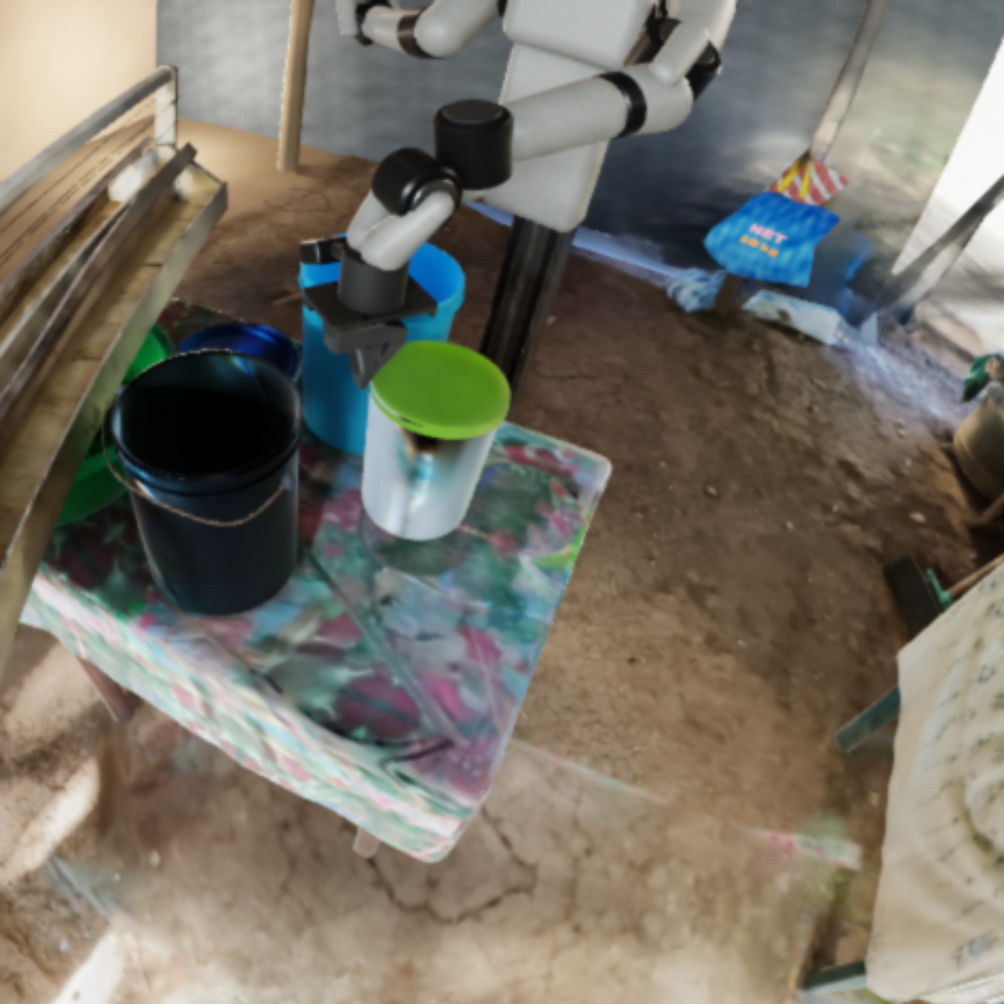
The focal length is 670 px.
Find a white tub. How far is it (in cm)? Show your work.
Location: (436, 495)
Edge pixels: (363, 459), (475, 489)
Apparent size = sqrt((475 - 363)^2 + (489 - 459)^2) = 116 px
Actual size: about 11.8 cm
Depth = focal length * actual size / apparent size = 670 * 11.8 / 116 = 68.2 cm
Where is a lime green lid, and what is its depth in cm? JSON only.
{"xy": [447, 381], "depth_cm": 63.3}
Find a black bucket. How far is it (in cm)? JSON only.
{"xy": [206, 544], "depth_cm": 53.8}
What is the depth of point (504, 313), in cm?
127.6
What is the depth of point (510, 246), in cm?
115.8
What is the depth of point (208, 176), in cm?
91.4
